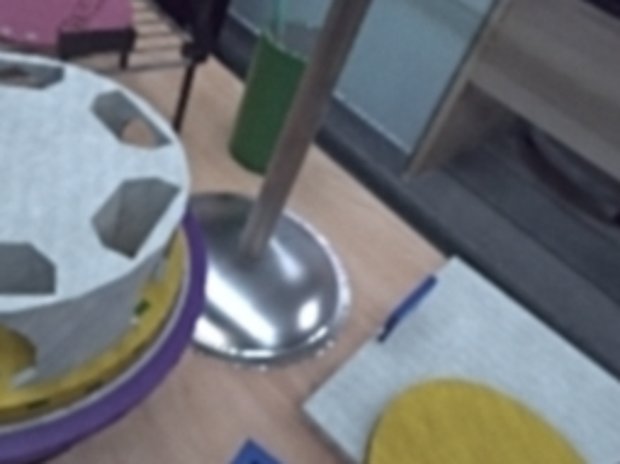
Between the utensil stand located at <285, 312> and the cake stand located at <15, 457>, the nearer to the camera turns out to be the cake stand.
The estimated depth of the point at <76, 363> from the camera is 211 mm.
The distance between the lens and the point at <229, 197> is 445 mm.
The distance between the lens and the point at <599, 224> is 1797 mm.
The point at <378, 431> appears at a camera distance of 334 mm.
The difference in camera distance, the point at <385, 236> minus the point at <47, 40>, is 105 mm.
